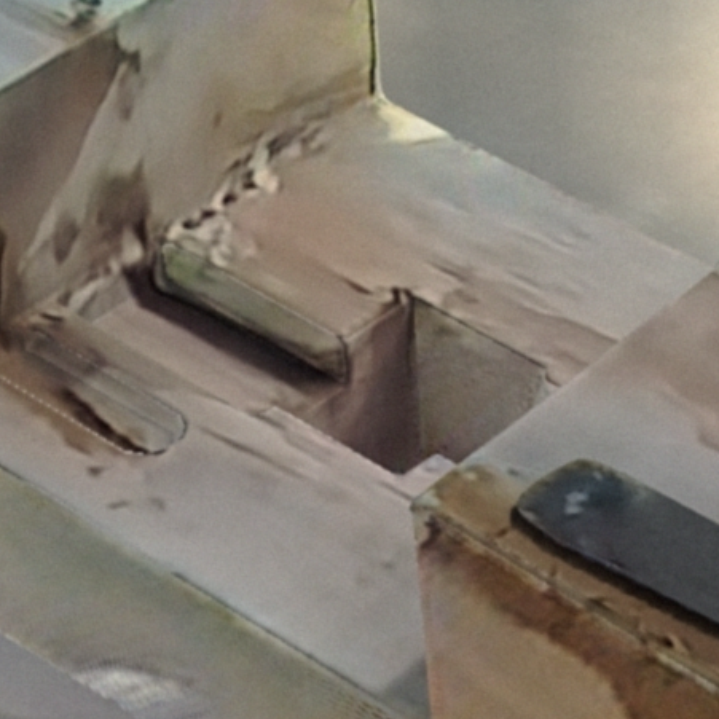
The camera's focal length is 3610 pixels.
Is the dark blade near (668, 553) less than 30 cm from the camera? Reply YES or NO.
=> NO.
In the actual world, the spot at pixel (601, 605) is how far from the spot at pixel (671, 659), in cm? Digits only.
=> 2.0
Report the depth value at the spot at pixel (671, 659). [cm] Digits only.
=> 70.7
